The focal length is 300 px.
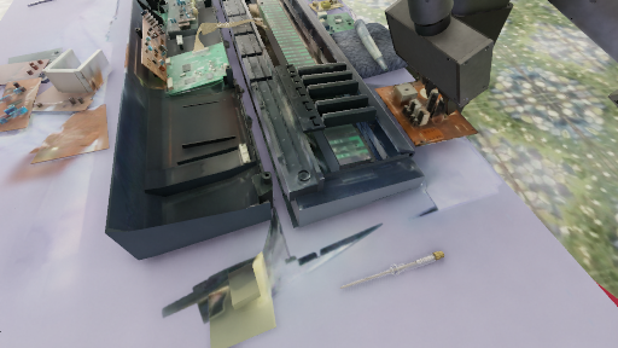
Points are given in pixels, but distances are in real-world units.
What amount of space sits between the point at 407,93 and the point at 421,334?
376mm

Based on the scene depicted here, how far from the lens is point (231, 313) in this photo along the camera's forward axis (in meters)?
0.374

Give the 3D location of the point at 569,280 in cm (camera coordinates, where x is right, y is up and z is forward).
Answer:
(33.4, -13.7, 38.7)

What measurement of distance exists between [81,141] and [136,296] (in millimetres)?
343

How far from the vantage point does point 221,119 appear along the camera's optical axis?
564 mm

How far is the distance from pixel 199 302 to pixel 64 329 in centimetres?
16.4

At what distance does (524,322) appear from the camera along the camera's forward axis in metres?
0.360

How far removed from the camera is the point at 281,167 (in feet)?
1.409

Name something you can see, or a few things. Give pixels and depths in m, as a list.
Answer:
- off-white bracket [95, 69]: 0.657 m
- brown circuit board [437, 127]: 0.512 m
- black chassis [186, 155]: 0.512 m

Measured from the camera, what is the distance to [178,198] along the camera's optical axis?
0.469m

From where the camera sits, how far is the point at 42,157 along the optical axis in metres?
0.542

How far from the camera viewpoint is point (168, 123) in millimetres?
557

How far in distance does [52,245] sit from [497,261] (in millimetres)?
628

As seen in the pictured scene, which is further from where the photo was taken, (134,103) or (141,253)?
(134,103)

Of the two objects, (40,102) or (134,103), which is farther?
(40,102)

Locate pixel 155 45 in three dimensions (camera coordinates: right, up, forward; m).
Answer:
(-0.336, 0.280, 0.658)

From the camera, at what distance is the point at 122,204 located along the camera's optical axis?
391 mm

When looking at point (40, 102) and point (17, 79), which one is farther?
point (17, 79)
